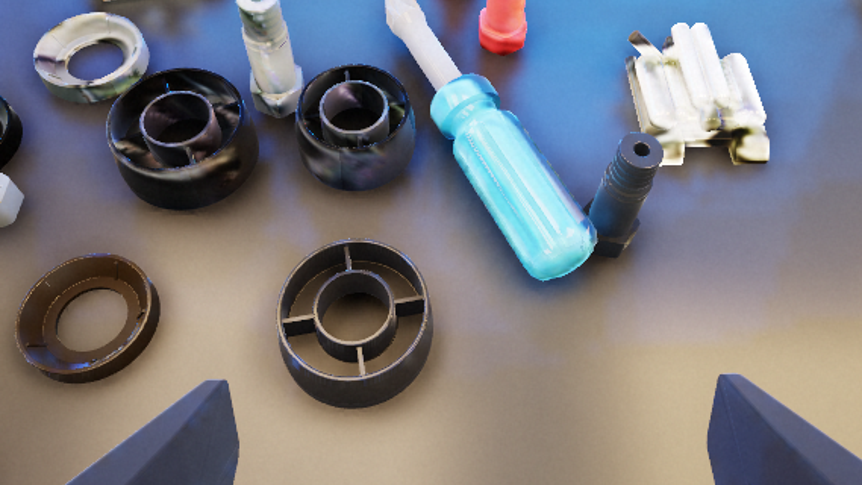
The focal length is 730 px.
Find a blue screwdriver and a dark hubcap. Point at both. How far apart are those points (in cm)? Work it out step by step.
Blue screwdriver: pixel (544, 220), depth ≈ 23.2 cm
Dark hubcap: pixel (118, 353), depth ≈ 21.4 cm
Offset in the image plane ≈ 13.1 cm
Depth offset = 23.2 − 21.4 = 1.8 cm
Distance = √(offset in the image plane² + depth offset²) = √(13.1² + 1.8²) = 13.2 cm
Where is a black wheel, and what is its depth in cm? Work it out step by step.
Position in the image: (391, 276)
Opposite edges: (343, 239), (367, 407)
Size in the image = √((367 − 343)² + (407 − 239)²) = 170 px
Physical size ≈ 5.0 cm
Distance = focal length × physical size / size in the image = 730 × 5.0 / 170 = 21.5 cm
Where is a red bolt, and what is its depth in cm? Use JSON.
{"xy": [503, 8], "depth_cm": 28.6}
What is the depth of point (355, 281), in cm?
22.4
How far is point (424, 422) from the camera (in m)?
0.218
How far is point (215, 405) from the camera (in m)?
0.096
